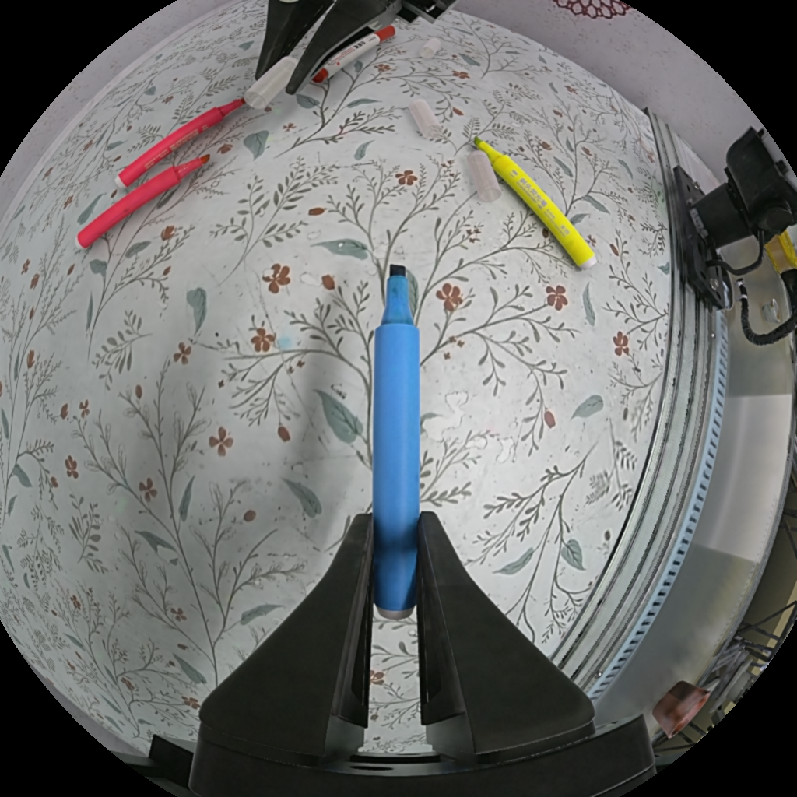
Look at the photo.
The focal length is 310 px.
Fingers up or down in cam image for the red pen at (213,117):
Up.
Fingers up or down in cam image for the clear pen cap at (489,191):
Up.
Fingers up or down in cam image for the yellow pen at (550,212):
Up.
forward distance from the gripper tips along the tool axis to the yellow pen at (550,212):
5.4 in.
